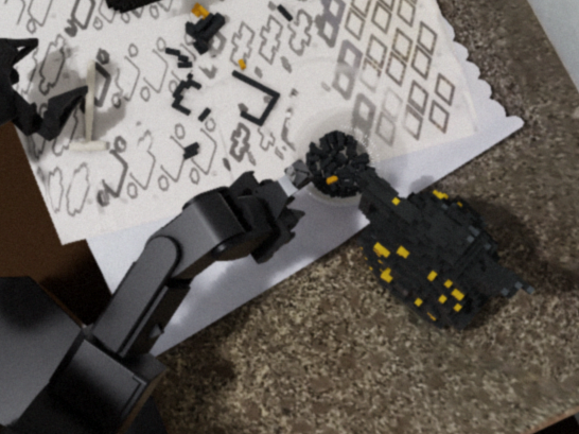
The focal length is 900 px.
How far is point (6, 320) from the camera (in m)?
1.773
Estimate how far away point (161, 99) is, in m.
1.345
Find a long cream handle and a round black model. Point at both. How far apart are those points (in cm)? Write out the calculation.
Long cream handle: at (90, 67), depth ≈ 134.5 cm
Round black model: at (459, 276), depth ≈ 113.1 cm
Difference across the image ≈ 59.7 cm
Depth difference = 134.5 − 113.1 = 21.4 cm
Distance = √(difference across the image² + depth difference²) = √(59.7² + 21.4²) = 63.4 cm
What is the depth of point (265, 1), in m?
1.388
